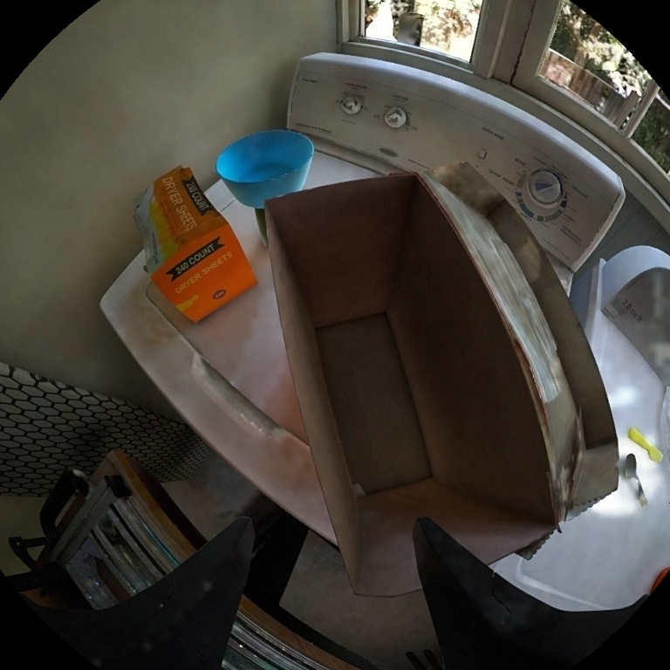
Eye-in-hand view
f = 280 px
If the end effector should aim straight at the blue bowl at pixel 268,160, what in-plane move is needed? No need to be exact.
Left: 9 cm / up: 26 cm

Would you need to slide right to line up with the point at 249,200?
No

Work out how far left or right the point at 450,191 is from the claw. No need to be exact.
Right: 9 cm

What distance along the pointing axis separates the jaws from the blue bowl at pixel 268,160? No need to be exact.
About 29 cm

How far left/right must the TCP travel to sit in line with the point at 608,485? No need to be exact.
Right: 17 cm

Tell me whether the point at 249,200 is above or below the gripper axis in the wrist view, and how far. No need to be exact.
Up: 18 cm

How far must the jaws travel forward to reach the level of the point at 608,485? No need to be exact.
About 1 cm

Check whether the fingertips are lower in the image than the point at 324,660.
No

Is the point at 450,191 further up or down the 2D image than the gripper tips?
Up

